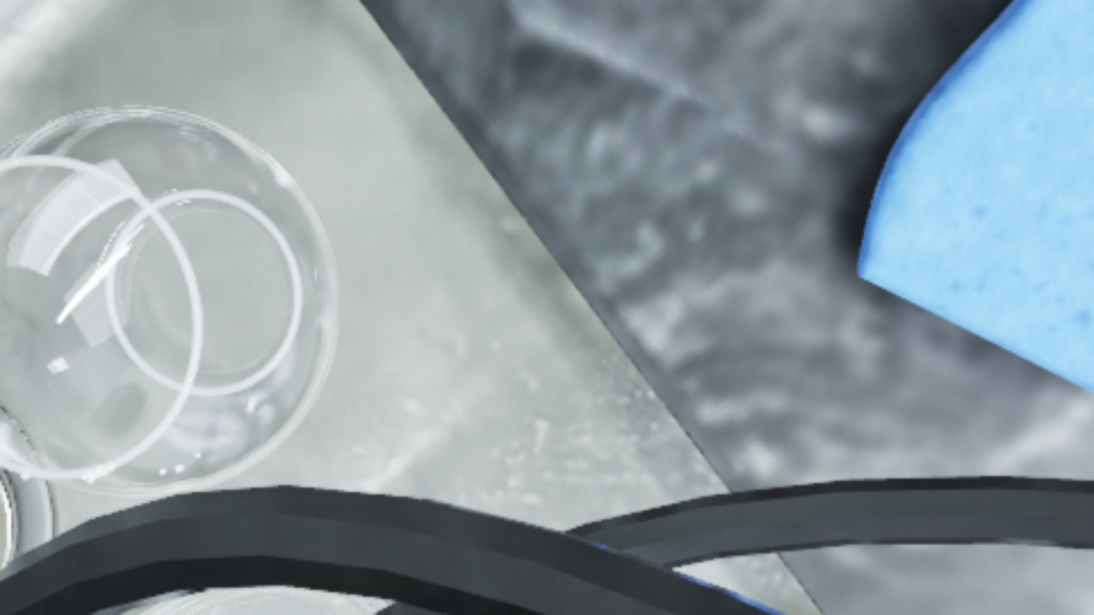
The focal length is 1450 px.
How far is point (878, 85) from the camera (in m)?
0.330
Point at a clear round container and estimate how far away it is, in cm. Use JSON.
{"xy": [183, 253], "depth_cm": 38.1}
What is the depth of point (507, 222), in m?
0.466
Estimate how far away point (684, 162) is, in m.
0.333
